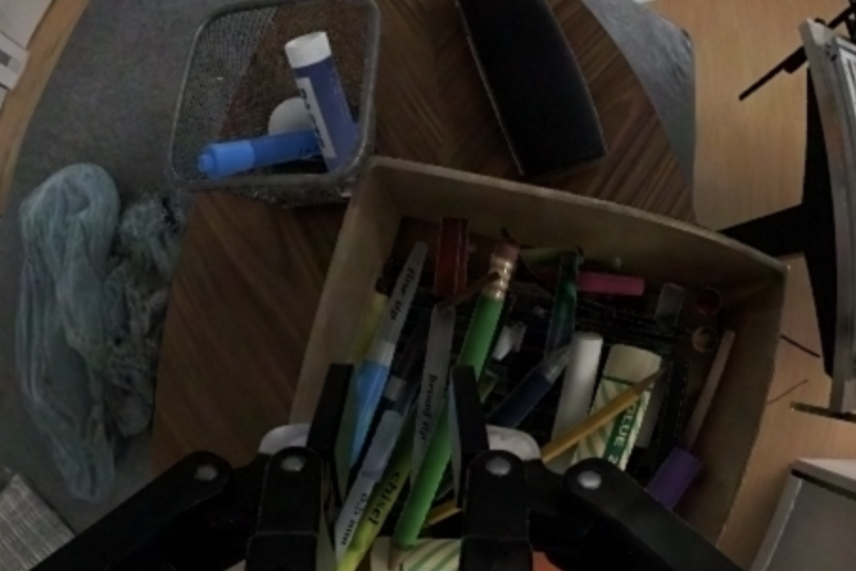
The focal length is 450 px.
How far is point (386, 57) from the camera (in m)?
0.31
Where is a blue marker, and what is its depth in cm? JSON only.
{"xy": [301, 144], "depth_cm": 24.0}
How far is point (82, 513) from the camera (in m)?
0.65
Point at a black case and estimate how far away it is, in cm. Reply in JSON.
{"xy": [547, 80], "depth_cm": 25.7}
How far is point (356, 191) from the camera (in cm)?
18.0
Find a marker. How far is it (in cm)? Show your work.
Location: (382, 345)
Endpoints: (376, 363), (426, 244)
Apparent size = sqrt((426 - 376)^2 + (363 - 244)^2) = 129 px
Actual size: about 6.7 cm
Depth = focal length * actual size / apparent size = 450 * 6.7 / 129 = 23.4 cm
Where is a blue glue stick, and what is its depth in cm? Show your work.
Location: (320, 104)
Endpoints: (306, 107), (343, 94)
Apparent size = sqrt((343 - 306)^2 + (107 - 94)^2) = 39 px
Actual size: about 2.1 cm
Depth = focal length * actual size / apparent size = 450 * 2.1 / 39 = 24.2 cm
